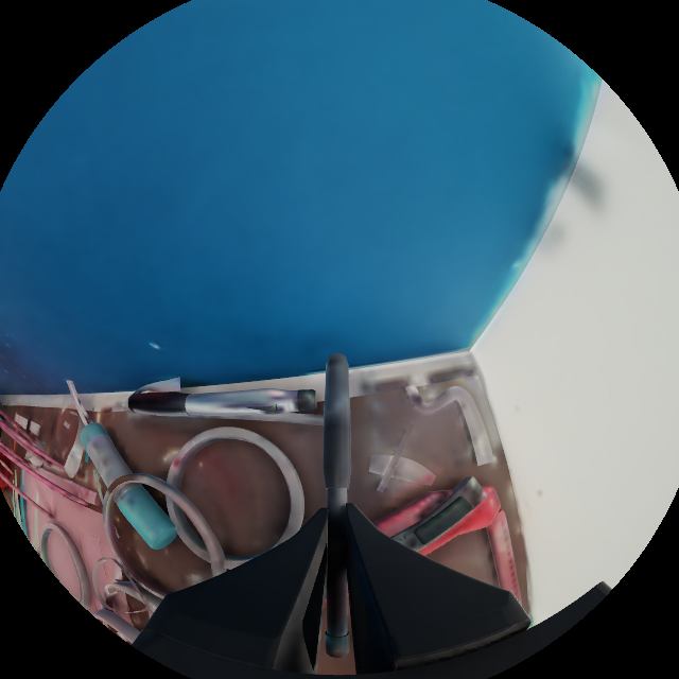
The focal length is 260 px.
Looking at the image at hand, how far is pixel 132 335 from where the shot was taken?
0.107 metres

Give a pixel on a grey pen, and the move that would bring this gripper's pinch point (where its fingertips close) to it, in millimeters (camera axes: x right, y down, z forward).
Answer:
(337, 495), offset (0, -11, 0)

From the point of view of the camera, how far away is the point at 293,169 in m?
0.061

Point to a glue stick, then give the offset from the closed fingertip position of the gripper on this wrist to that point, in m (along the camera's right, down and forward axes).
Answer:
(105, 447), offset (-0.167, 0.007, 0.033)

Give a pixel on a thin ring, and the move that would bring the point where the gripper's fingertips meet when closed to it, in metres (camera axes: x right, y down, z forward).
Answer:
(218,566), offset (-0.064, 0.051, 0.004)

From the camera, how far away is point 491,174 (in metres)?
0.065

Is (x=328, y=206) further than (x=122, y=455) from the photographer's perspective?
No

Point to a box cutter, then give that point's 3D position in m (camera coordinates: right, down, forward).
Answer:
[474, 502], at (0.073, 0.088, 0.105)

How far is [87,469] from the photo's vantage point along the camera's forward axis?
0.119 meters

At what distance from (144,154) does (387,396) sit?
0.172 metres

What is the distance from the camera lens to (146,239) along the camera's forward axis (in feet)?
0.221

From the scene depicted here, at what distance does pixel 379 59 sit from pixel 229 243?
0.074 meters

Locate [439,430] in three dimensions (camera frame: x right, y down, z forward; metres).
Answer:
(0.064, 0.058, 0.148)

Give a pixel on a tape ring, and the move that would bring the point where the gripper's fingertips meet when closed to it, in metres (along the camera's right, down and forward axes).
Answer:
(195, 447), offset (-0.090, -0.002, 0.051)

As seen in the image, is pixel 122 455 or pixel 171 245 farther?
pixel 122 455

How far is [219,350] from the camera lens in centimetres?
13.2

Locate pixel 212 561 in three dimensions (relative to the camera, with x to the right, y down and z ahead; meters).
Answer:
(-0.068, 0.118, 0.087)

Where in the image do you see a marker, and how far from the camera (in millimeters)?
(262, 396), 144 millimeters

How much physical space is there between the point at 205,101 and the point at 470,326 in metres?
0.169

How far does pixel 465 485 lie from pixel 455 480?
0.064ft

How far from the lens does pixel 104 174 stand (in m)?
0.042

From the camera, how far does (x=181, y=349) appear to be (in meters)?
0.125

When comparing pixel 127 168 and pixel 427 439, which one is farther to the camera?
pixel 427 439
